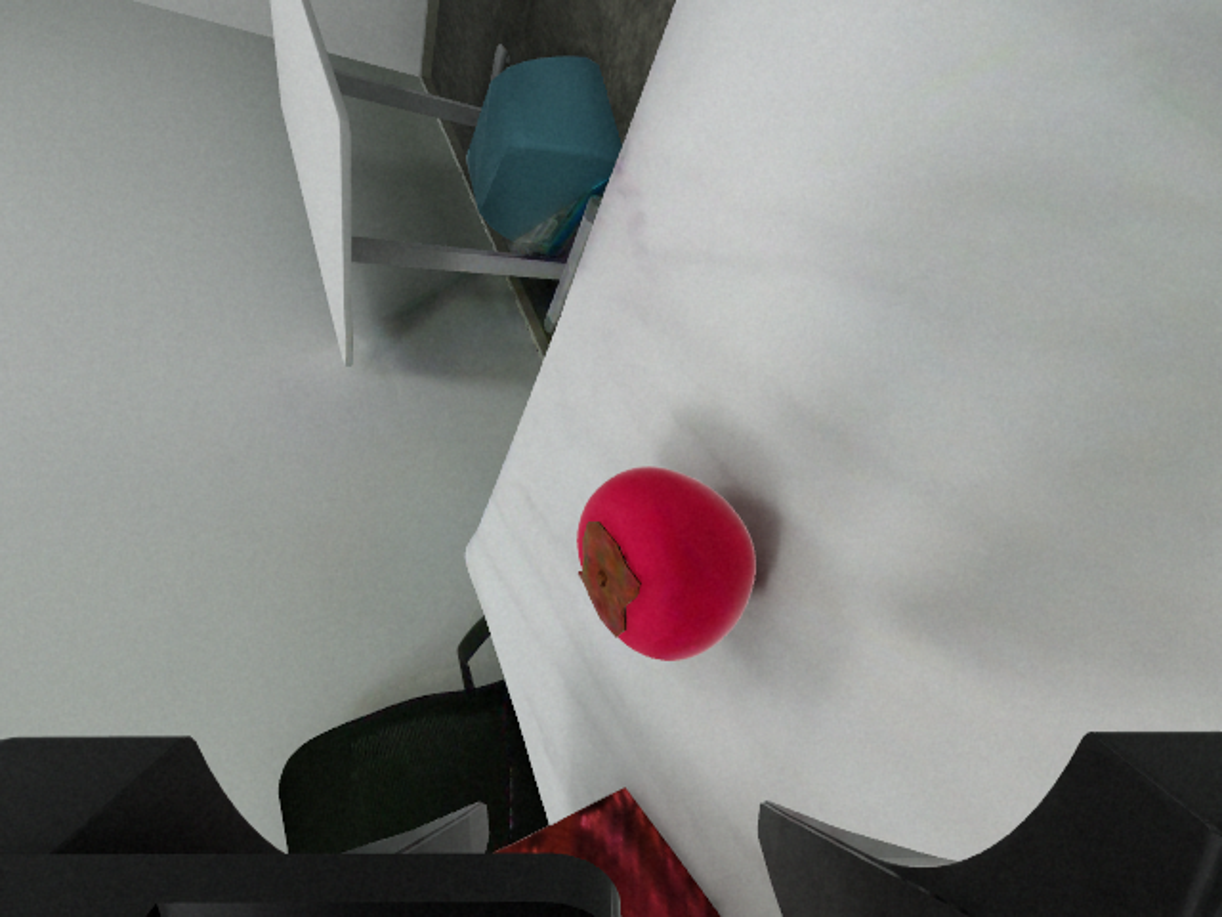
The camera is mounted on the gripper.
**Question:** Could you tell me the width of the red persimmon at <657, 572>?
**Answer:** 0.072 m

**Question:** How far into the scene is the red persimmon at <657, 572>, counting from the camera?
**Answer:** 0.179 m

